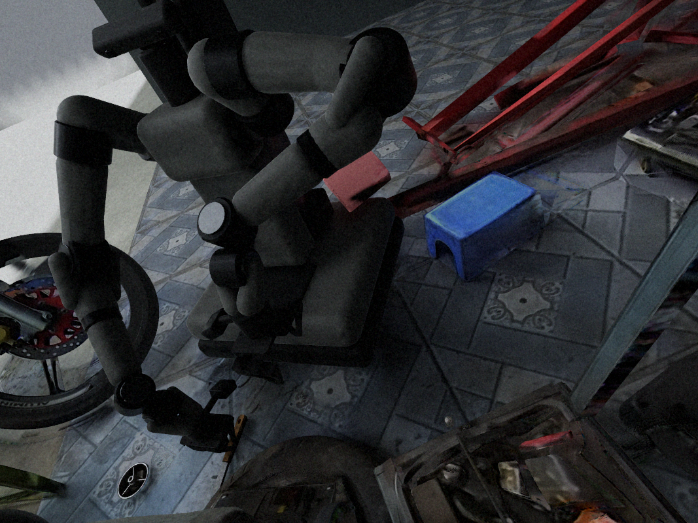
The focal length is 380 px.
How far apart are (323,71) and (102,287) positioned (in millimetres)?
601

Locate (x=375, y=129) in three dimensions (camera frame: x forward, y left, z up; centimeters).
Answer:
(45.7, -3.3, 16.2)

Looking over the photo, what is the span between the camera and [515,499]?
1.539 ft

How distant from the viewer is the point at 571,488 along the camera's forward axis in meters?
0.430

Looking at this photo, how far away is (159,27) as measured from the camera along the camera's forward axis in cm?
58.0

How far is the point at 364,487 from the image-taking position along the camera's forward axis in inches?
25.19

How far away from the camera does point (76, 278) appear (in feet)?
2.373

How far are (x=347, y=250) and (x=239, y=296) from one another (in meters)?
0.435

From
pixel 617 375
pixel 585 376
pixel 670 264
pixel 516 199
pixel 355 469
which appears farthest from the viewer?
pixel 516 199

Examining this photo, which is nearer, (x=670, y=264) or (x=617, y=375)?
(x=670, y=264)

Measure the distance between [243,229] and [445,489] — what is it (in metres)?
0.442

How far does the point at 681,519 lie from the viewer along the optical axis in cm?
39.9

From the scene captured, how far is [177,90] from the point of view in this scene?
66.8 cm

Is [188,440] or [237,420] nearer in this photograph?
[188,440]

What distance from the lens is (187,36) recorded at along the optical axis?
0.707m

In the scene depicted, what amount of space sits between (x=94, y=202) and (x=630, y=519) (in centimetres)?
94.9

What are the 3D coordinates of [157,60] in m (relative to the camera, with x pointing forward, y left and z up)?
(0.636, 0.316, 0.334)
